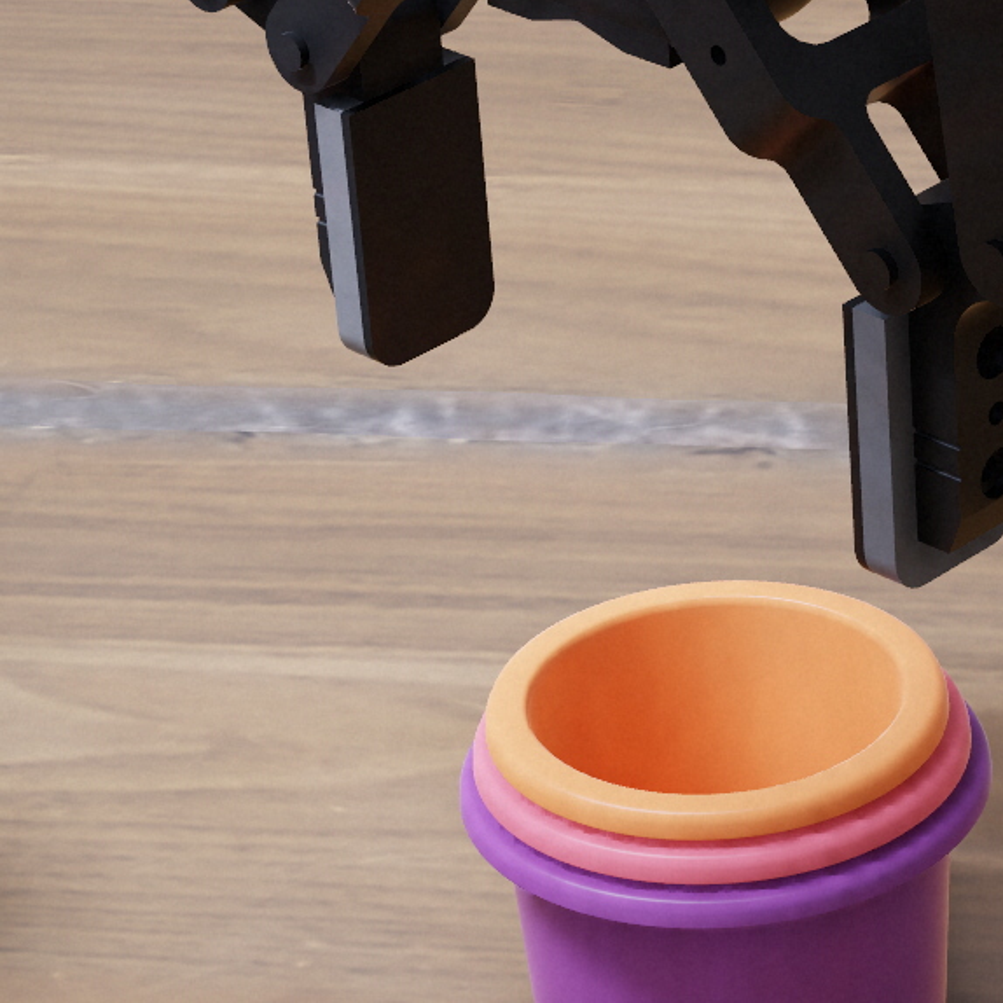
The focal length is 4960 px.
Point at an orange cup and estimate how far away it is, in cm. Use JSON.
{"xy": [755, 673], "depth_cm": 65.9}
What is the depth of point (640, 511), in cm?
78.7
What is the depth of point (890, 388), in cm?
57.5
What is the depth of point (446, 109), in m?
0.64
